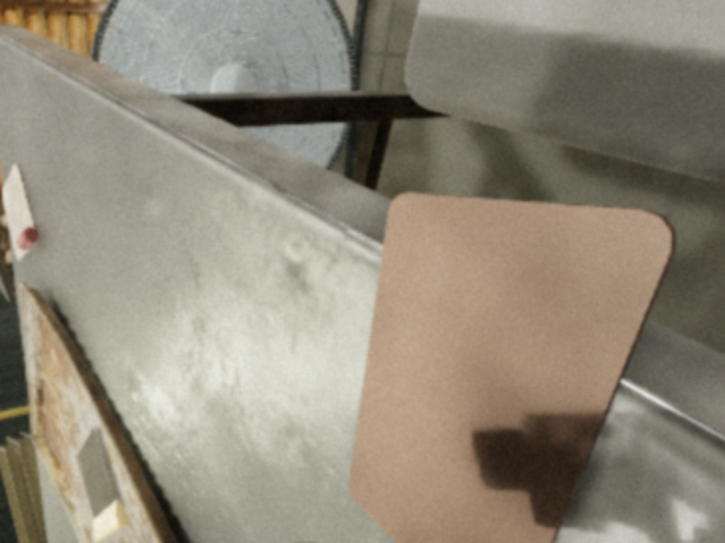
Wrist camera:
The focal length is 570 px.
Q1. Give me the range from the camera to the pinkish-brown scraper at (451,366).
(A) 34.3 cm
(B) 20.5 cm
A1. B

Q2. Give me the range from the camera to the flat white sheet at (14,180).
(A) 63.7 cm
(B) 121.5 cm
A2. A

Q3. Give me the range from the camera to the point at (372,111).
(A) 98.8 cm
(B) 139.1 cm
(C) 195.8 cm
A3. A

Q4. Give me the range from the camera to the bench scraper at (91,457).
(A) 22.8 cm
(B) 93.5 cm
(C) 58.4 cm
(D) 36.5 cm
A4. C

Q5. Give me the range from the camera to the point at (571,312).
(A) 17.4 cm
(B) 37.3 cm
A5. A

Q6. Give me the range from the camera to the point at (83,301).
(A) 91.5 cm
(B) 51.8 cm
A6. B

